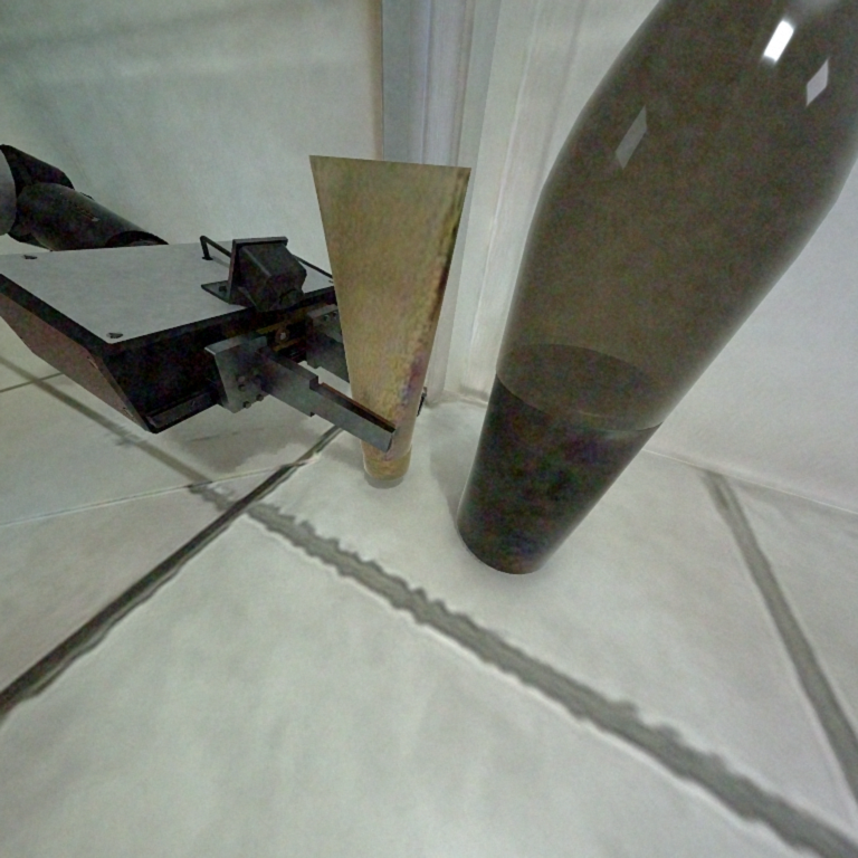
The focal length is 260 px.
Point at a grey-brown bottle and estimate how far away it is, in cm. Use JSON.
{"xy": [651, 222], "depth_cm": 5.0}
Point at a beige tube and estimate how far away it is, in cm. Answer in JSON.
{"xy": [411, 205], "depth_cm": 9.0}
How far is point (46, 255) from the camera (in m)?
0.120
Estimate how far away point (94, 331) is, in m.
0.100
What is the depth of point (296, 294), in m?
0.134
